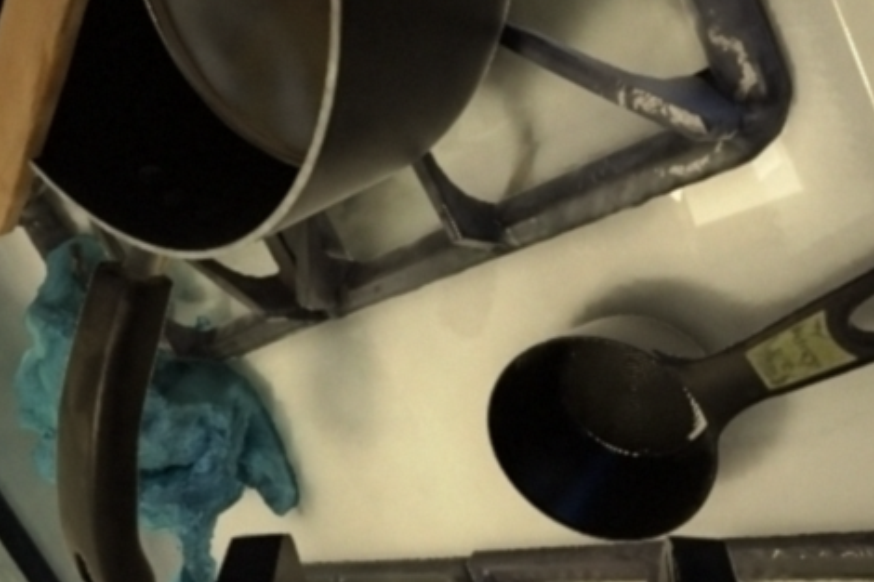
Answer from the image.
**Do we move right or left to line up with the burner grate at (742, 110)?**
Right, that's it.

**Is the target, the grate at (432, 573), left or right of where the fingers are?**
From what I can see, left.

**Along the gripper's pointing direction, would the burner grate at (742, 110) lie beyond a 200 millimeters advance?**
No.

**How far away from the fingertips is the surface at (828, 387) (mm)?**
The surface at (828, 387) is 194 millimeters away.

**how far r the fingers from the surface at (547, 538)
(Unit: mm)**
278 millimeters.

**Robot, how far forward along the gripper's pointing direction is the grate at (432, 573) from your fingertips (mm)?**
195 millimeters forward.

